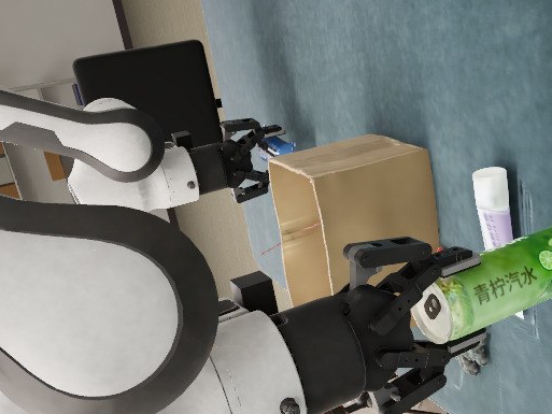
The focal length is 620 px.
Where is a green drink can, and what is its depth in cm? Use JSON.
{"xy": [529, 263], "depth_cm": 48.2}
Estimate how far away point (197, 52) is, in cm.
203.9
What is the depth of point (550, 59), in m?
0.538
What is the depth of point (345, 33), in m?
0.836
